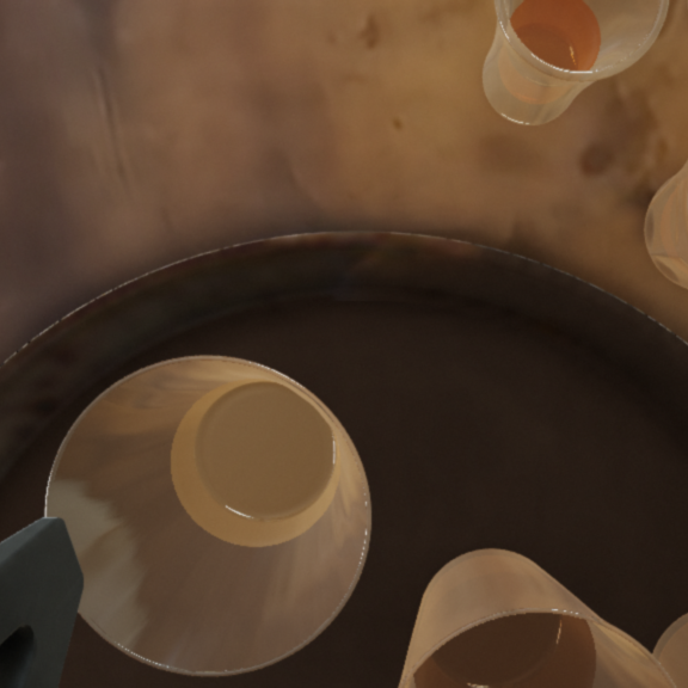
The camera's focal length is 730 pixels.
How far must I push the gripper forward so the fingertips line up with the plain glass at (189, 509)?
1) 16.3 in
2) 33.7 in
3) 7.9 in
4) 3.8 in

4) 3.8 in

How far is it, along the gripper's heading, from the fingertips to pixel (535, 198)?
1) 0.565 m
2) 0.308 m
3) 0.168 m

3) 0.168 m

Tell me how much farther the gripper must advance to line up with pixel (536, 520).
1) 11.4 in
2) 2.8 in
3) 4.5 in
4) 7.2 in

3) 4.5 in

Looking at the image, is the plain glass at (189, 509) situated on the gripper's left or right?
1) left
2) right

1) left

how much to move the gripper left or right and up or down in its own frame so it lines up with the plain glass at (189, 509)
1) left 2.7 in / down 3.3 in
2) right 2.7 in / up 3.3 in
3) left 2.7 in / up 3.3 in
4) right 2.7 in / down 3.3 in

1) left 2.7 in / down 3.3 in

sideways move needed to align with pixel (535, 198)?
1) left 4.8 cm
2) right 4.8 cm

2) right 4.8 cm

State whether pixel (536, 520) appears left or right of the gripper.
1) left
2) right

2) right

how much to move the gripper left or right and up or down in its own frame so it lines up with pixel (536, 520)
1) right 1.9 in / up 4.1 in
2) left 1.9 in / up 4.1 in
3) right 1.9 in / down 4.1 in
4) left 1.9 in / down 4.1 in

3) right 1.9 in / down 4.1 in

